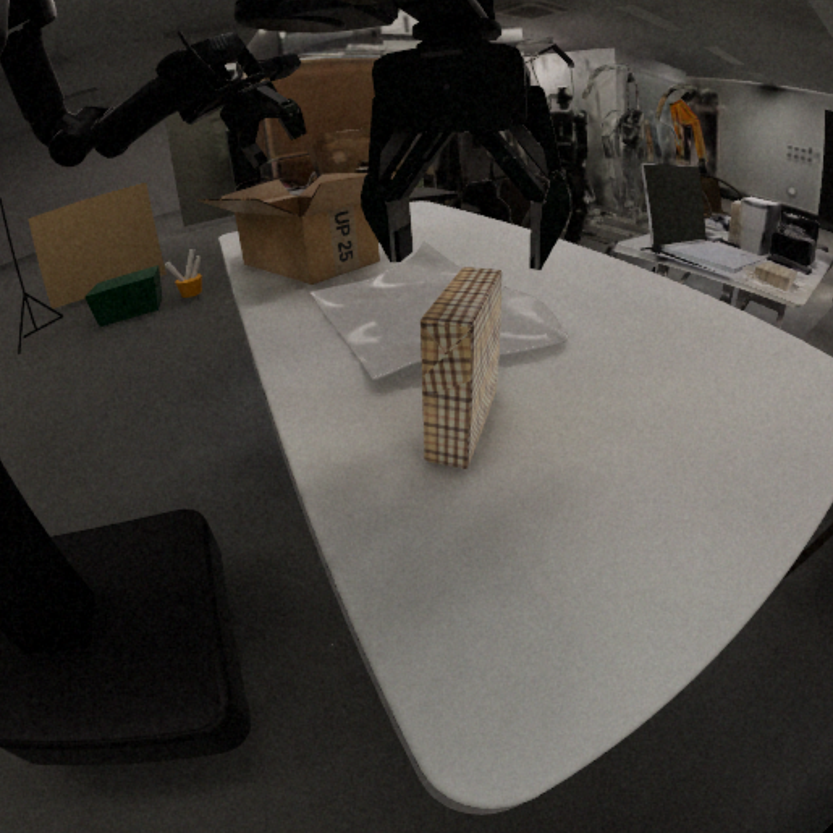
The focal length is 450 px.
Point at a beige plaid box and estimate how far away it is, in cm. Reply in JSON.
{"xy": [468, 327], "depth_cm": 23.0}
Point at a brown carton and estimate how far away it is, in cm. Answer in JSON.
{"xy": [338, 235], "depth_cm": 63.1}
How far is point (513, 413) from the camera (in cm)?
32.7
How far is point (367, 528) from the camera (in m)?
0.245
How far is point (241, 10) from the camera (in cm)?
20.3
